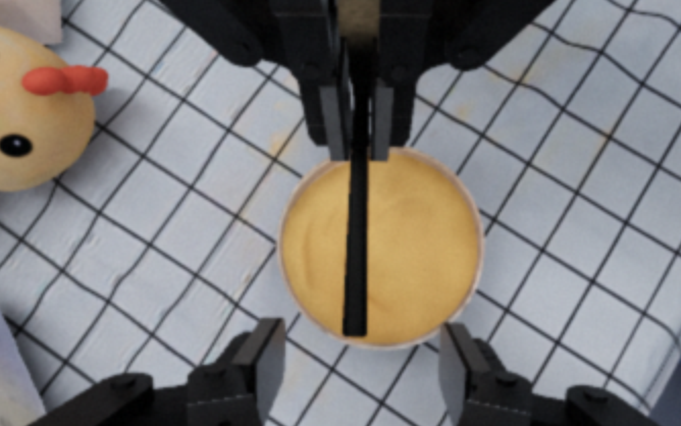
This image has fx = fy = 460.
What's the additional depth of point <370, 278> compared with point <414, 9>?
164 mm

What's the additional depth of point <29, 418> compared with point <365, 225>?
119 mm

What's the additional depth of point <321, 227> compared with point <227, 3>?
152 mm

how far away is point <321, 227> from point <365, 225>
110 mm

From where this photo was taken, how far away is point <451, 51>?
121 mm

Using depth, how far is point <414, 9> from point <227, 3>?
46 mm

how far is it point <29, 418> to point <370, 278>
216 mm

